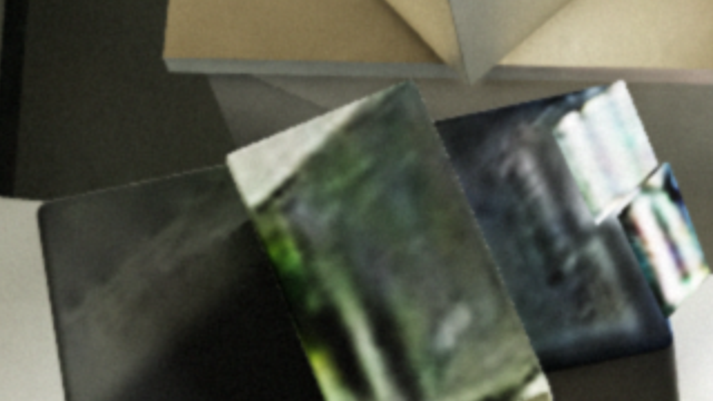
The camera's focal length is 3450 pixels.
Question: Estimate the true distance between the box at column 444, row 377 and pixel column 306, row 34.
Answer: 0.55 m

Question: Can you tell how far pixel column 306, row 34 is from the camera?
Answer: 2.61 m

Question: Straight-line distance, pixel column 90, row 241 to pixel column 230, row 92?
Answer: 0.44 m

